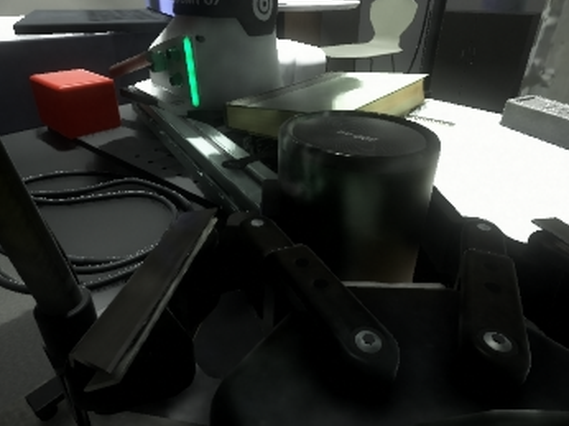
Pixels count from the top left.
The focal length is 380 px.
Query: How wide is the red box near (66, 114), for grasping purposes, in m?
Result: 0.110 metres
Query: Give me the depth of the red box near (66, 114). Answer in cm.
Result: 46.5 centimetres
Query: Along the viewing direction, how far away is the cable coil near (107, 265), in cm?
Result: 26.7 centimetres
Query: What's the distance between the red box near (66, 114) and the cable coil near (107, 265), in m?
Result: 0.283 metres
